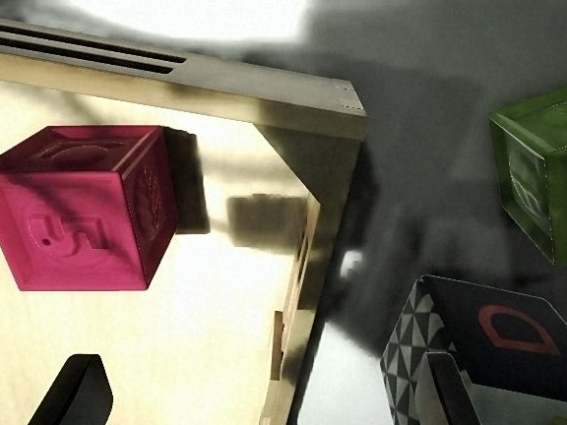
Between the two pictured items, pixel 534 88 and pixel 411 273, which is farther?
pixel 411 273

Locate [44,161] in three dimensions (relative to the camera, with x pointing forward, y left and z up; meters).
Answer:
(0.166, 0.093, 0.020)

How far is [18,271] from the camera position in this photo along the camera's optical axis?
17.0cm

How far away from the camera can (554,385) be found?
0.575 ft

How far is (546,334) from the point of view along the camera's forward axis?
20.3 centimetres

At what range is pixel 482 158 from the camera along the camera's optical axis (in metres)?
0.201

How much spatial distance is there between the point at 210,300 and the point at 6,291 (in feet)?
0.385

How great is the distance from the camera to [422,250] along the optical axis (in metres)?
0.228

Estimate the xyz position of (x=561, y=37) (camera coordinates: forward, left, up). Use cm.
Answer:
(17.3, -11.8, 7.4)

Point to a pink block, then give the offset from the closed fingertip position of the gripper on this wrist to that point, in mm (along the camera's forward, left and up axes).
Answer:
(107, 183), offset (25, 58, 49)

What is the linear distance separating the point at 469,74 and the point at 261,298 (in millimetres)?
159

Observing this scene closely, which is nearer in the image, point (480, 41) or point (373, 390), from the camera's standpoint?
point (480, 41)

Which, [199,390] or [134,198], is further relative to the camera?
[199,390]

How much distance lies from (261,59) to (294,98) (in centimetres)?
5.0

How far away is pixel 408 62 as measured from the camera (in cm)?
18.0

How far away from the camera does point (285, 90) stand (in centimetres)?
15.1

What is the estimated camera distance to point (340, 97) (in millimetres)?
155

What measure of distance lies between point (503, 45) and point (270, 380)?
0.612ft
